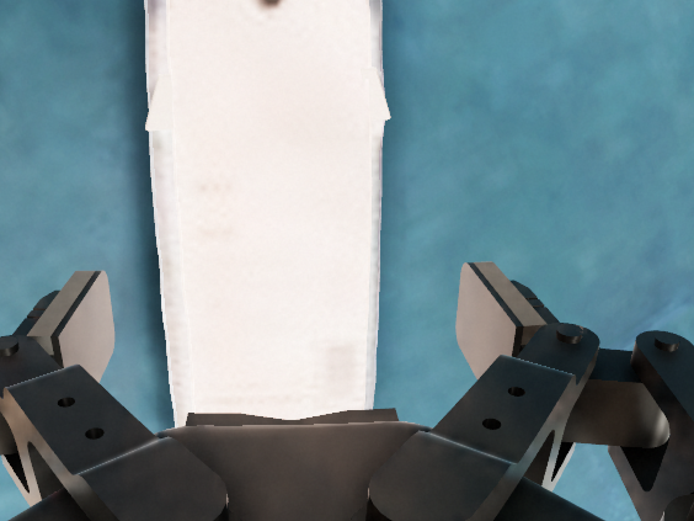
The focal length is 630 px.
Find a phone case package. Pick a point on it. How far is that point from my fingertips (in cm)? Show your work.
Where the fingertips would meet: pixel (285, 294), depth ≈ 15.5 cm
Phone case package: pixel (298, 180), depth ≈ 17.8 cm
Forward = object depth − fingertip depth = 17.8 − 15.5 = 2.3 cm
Right of the fingertips ≈ 0.5 cm
Down from the fingertips ≈ -3.0 cm
Distance = √(forward² + right² + down²) = √(2.3² + 0.5² + (-3.0)²) = 3.8 cm
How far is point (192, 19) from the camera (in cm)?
16.5
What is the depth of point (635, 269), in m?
0.205
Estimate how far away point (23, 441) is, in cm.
8.4
